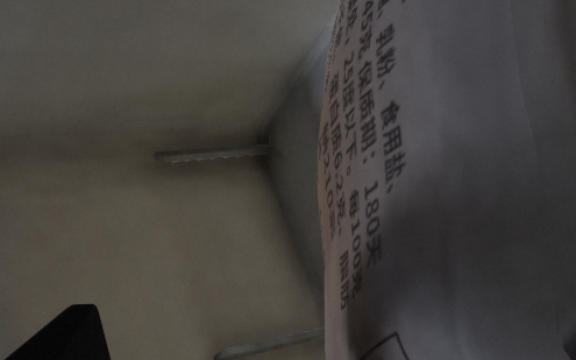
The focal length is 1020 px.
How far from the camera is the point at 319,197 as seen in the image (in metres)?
0.152

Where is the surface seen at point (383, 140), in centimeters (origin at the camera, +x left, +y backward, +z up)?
(-1.2, -12.4, 0.5)

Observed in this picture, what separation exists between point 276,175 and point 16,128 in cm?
7.2

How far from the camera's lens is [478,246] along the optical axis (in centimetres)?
10.1

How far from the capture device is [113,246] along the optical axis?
26.3 cm

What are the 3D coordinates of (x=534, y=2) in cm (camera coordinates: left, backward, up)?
(-2.8, -11.4, 2.0)

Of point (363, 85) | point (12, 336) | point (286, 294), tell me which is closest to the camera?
point (363, 85)

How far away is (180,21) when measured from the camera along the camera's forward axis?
0.769 ft

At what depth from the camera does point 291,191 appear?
0.281 m

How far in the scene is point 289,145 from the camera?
0.279 metres

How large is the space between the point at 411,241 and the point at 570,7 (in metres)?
0.031

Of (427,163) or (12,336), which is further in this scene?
(12,336)

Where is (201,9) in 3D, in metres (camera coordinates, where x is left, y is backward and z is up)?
(0.019, -0.233, 0.038)

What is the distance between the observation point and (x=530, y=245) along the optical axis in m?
0.097

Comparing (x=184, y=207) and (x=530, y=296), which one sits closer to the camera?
(x=530, y=296)

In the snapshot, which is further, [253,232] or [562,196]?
[253,232]

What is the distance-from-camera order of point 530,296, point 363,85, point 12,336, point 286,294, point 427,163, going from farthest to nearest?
point 286,294
point 12,336
point 363,85
point 427,163
point 530,296

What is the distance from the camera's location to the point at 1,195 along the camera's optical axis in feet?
0.853

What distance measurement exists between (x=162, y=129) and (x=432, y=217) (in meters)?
0.172

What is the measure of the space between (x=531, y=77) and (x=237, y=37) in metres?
0.144

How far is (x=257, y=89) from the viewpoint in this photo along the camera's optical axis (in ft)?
0.882

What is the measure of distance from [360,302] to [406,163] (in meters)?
0.017
